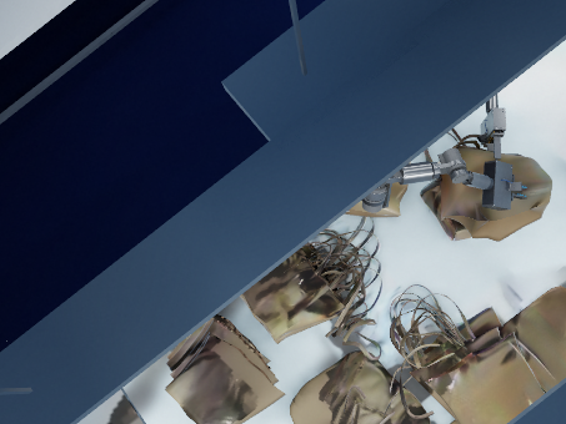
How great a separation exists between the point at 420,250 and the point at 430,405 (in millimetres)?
585

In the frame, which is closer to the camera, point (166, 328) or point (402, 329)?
point (166, 328)

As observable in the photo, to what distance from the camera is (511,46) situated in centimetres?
90.1

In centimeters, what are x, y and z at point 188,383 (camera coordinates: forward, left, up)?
(203.9, 32.2, -58.2)

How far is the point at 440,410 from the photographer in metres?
2.241

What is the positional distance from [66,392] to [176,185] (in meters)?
2.599

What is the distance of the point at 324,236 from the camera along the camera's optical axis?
8.081 feet

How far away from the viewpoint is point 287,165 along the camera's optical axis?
2.933 ft

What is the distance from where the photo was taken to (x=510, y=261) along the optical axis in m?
2.354

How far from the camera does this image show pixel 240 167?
0.902 m

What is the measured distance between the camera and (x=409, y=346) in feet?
7.237

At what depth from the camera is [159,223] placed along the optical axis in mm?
3347

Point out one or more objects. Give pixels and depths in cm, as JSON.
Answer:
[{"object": "brown straps", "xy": [420, 378], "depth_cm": 221.7}]

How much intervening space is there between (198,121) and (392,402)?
195.9 cm

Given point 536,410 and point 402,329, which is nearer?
point 536,410

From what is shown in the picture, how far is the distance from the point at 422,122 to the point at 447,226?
1552 mm

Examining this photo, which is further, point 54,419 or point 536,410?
point 54,419

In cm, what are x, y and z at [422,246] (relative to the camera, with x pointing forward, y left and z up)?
(240.7, -54.2, -13.5)
